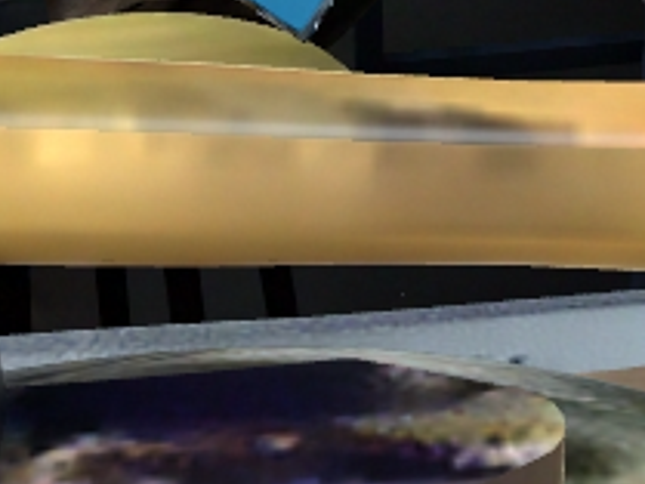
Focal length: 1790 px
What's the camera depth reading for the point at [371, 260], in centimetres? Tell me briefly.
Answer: 26.3 centimetres from the camera.
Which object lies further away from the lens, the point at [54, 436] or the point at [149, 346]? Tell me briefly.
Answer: That's the point at [149, 346].
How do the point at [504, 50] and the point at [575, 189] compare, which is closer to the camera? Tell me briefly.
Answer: The point at [575, 189] is nearer the lens.
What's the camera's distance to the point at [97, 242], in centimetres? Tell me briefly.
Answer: The depth is 25.7 centimetres.
